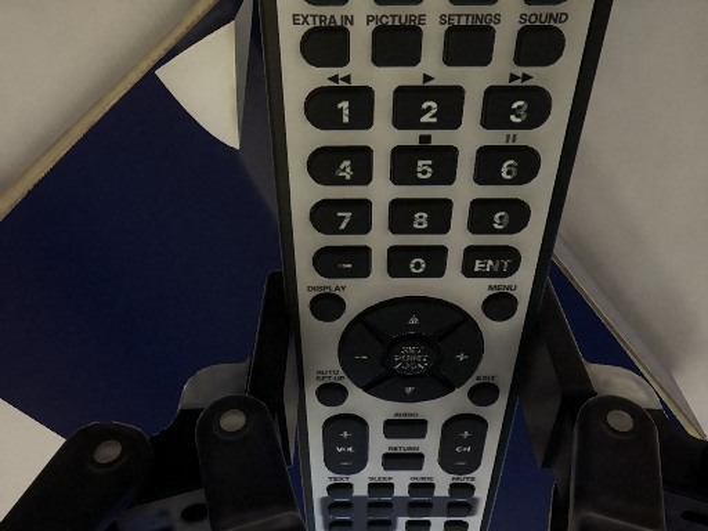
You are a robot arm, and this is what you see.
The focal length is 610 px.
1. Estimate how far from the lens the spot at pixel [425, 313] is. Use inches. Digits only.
4.7
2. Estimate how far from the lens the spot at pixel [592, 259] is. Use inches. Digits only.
9.5
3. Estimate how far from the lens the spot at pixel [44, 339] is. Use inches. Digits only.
8.0
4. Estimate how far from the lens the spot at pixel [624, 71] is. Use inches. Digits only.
7.7
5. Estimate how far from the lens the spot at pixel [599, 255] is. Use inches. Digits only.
9.4
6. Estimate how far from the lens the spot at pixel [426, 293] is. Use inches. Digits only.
4.6
